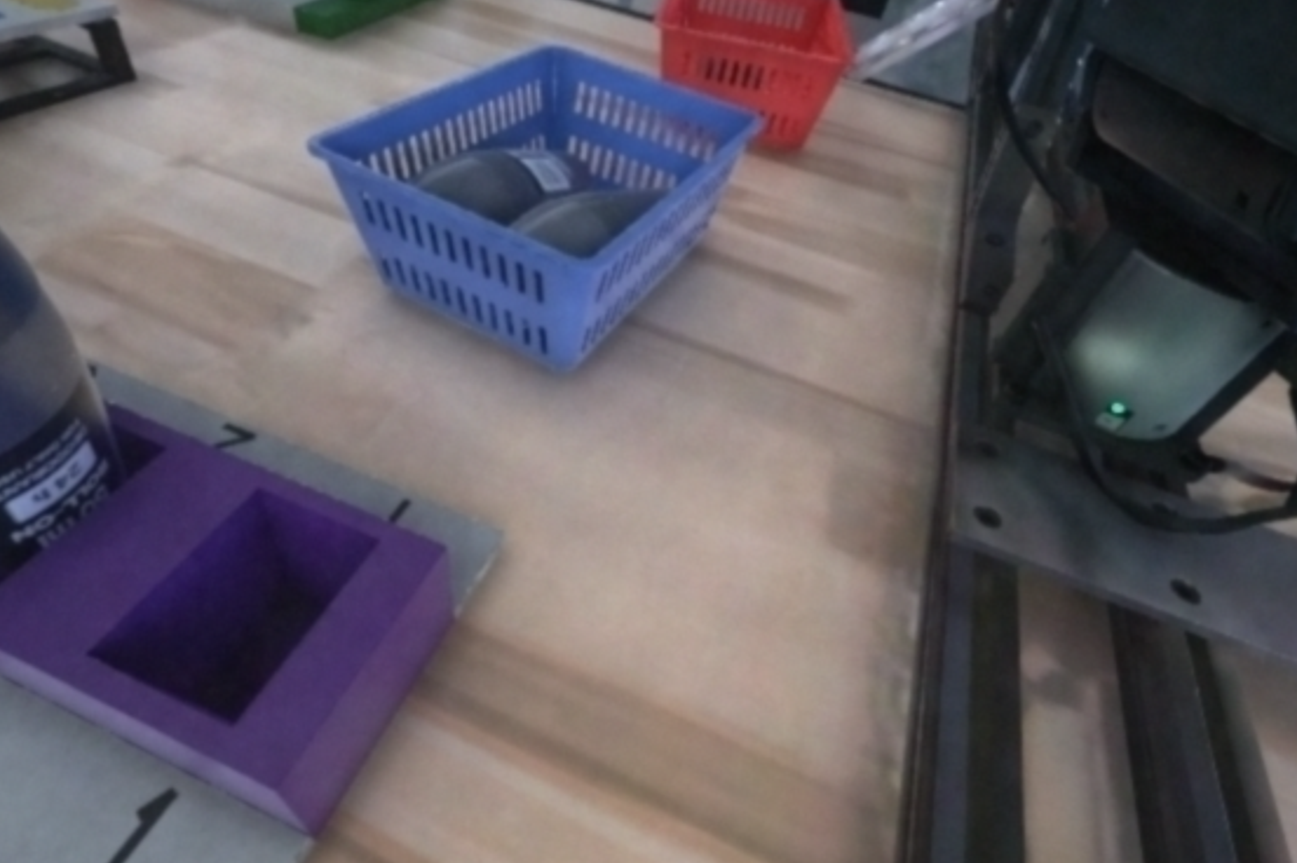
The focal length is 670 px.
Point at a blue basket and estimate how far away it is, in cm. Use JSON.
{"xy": [582, 324], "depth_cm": 22.6}
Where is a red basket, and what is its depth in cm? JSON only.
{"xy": [815, 48], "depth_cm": 46.9}
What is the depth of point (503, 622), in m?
0.179
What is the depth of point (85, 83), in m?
0.341
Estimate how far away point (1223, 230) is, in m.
0.182
